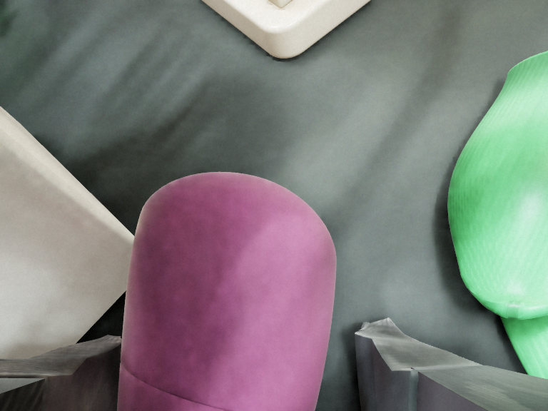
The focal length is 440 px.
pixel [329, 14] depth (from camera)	0.121 m.
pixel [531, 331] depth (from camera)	0.077 m.
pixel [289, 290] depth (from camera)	0.065 m.
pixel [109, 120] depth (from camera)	0.132 m.
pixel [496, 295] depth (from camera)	0.075 m.
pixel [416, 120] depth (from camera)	0.108 m.
